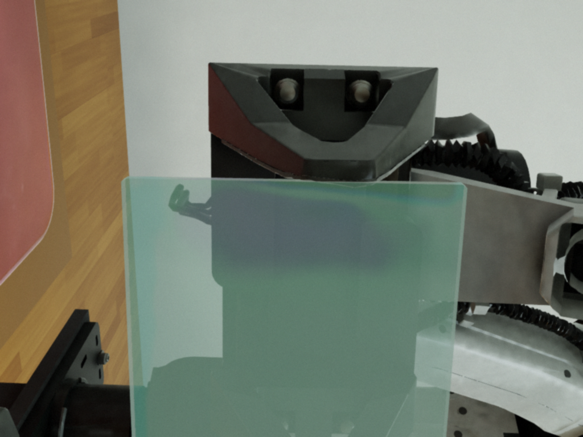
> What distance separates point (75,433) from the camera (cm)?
Its depth is about 46.7 centimetres.
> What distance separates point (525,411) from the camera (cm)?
Its depth is about 41.1 centimetres.
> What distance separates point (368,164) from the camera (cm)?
Its depth is about 12.8 centimetres.
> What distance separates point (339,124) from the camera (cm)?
Its depth is about 18.5 centimetres.
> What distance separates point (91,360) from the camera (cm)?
Its depth is about 56.1 centimetres.
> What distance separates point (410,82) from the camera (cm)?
Its depth is about 18.2 centimetres.
